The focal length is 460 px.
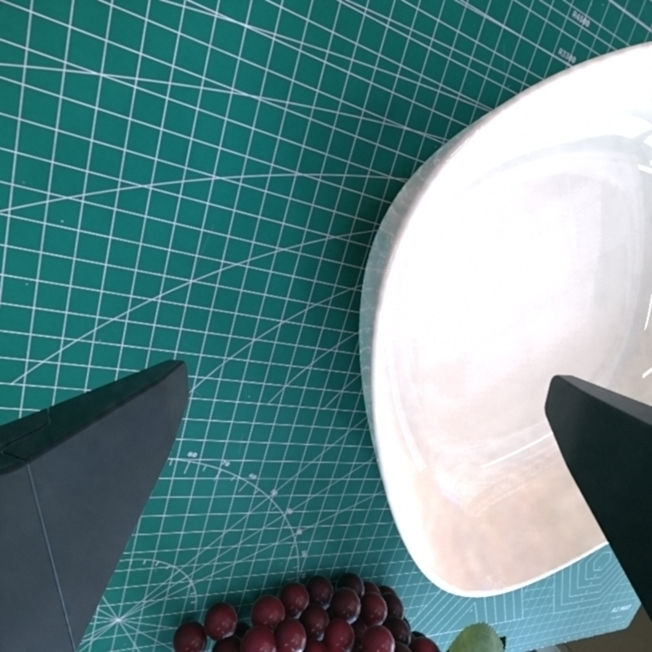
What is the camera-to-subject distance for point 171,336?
0.595ft

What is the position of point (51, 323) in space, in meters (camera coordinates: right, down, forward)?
(-0.098, -0.001, 0.163)

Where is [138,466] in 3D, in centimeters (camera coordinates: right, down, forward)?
(-3.6, 2.7, 8.7)

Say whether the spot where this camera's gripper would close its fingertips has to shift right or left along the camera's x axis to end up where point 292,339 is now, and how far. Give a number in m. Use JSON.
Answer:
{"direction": "left", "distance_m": 0.025}

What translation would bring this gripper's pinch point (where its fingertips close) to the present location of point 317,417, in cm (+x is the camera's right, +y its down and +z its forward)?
(-1.4, 2.9, 11.0)

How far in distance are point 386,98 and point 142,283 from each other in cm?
11.9

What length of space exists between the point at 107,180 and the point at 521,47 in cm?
17.6

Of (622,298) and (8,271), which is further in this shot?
(622,298)

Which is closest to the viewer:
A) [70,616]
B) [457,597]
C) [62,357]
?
[70,616]

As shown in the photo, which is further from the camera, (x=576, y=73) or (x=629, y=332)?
(x=629, y=332)

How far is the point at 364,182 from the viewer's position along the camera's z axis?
0.620 feet

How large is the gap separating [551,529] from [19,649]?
0.258 metres

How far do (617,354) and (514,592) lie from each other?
0.650ft

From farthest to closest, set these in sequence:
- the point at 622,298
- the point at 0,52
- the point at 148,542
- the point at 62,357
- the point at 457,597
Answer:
the point at 457,597 → the point at 622,298 → the point at 148,542 → the point at 62,357 → the point at 0,52

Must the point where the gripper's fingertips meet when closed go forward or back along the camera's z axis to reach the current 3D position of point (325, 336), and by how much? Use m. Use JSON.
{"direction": "forward", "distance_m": 0.096}

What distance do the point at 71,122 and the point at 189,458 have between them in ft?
0.450

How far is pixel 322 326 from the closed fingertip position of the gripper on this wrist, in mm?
96

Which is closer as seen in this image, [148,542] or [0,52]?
[0,52]

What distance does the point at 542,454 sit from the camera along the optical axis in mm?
275

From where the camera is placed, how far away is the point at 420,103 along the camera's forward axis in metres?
0.186

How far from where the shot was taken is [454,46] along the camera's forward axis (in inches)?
7.22

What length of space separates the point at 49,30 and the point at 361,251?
5.07 inches

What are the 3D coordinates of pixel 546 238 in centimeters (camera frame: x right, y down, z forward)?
(11.0, -4.4, 22.9)

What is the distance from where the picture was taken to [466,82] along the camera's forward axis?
19.1cm

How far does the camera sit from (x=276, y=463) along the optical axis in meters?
0.221

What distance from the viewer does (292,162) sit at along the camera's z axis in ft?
0.576

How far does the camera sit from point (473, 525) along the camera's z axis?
0.797 feet
